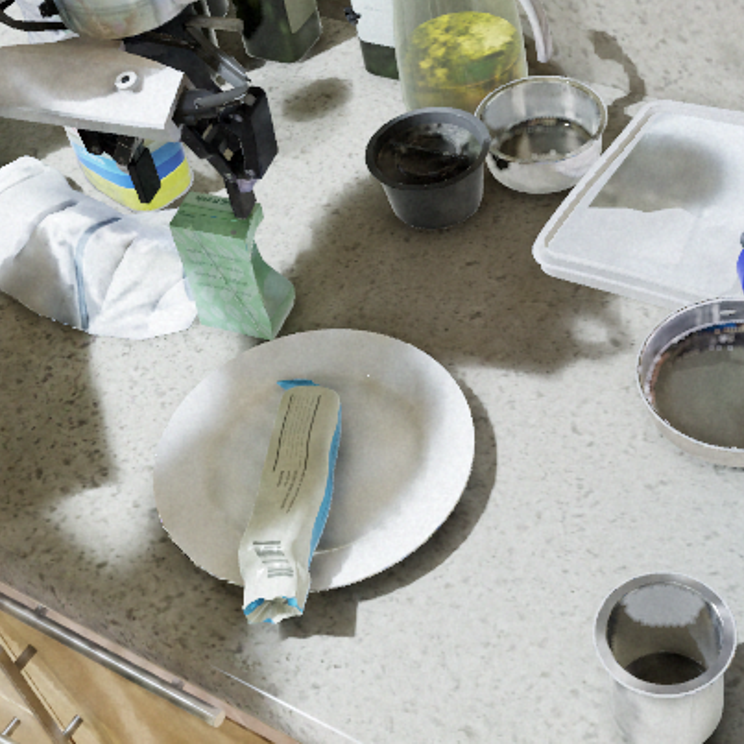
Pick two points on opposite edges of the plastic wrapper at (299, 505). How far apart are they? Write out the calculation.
Physical size ~ 4.8 cm
Edge pixels: (257, 496), (328, 512)
Apparent size = sqrt((328 - 257)**2 + (512 - 496)**2) = 73 px
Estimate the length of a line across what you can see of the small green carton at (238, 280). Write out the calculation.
Physical size ~ 11.8 cm
Edge pixels: (210, 194), (258, 337)
Apparent size = sqrt((258 - 210)**2 + (337 - 194)**2) = 151 px
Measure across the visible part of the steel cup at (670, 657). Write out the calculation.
Physical size ~ 7.2 cm
Edge pixels: (598, 657), (734, 657)
Apparent size = 734 - 598 = 136 px
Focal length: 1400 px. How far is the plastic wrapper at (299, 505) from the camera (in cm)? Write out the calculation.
Depth = focal length * physical size / apparent size = 1400 * 4.8 / 73 = 92.1 cm
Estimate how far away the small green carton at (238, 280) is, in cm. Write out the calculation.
Depth = focal length * physical size / apparent size = 1400 * 11.8 / 151 = 109.4 cm
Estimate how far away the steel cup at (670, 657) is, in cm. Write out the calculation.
Depth = focal length * physical size / apparent size = 1400 * 7.2 / 136 = 74.1 cm
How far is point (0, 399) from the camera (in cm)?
106.1
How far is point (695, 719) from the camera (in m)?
0.776
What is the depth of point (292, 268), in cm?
111.6
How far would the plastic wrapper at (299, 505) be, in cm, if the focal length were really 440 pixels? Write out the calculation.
Depth = focal length * physical size / apparent size = 440 * 4.8 / 73 = 28.9 cm
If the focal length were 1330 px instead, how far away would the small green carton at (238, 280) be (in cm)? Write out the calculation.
Depth = focal length * physical size / apparent size = 1330 * 11.8 / 151 = 103.9 cm
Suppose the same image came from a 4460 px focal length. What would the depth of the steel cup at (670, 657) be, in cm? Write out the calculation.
Depth = focal length * physical size / apparent size = 4460 * 7.2 / 136 = 236.1 cm
